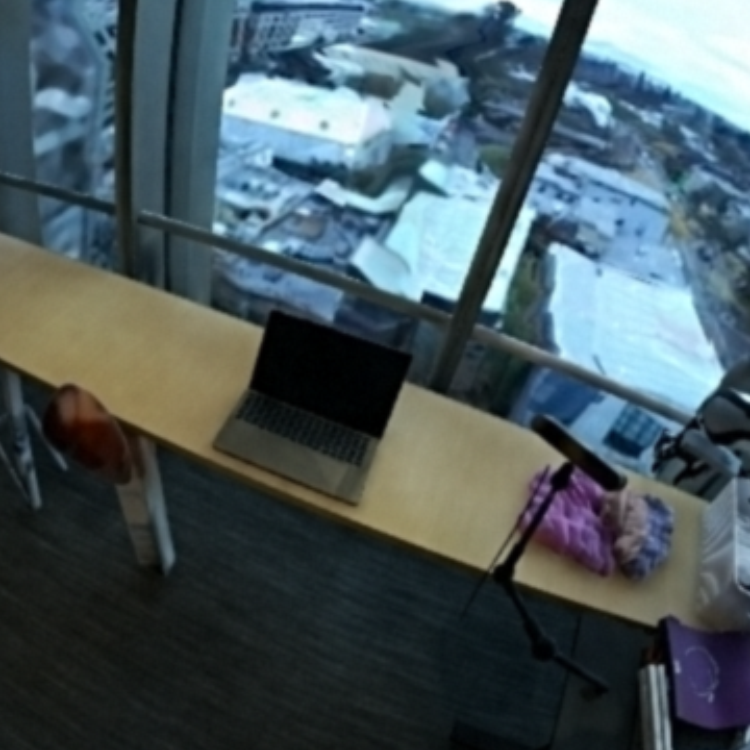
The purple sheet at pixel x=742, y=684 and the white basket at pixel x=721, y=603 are eight inches apart.
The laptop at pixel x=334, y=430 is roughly thirteen inches across.
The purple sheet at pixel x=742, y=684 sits thirty-five inches from the camera.
